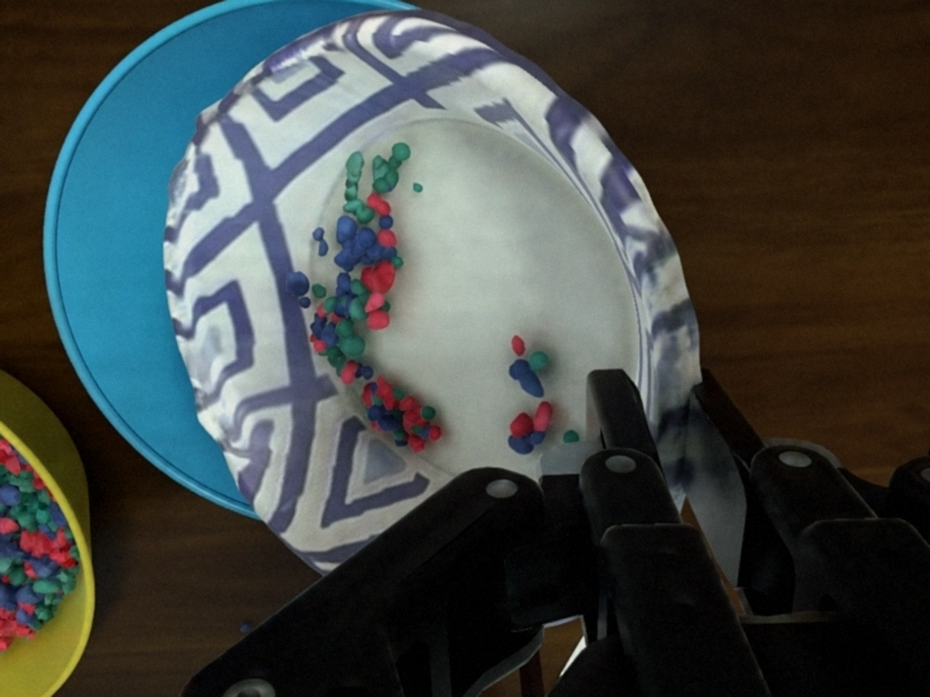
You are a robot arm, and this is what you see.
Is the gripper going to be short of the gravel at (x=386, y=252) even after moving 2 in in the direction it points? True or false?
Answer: true
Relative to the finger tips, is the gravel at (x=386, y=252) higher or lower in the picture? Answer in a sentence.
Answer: In the picture, the gravel at (x=386, y=252) appears higher than the finger tips.
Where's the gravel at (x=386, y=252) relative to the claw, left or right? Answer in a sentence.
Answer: Relative to my fingers, the gravel at (x=386, y=252) is on my left.
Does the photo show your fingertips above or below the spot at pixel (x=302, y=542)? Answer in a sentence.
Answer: The fingertips appear above the spot at pixel (x=302, y=542) in the photo.
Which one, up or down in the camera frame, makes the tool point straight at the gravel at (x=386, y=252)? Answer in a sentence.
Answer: For the jaws to point directly at the gravel at (x=386, y=252), the camera frame direction is up.
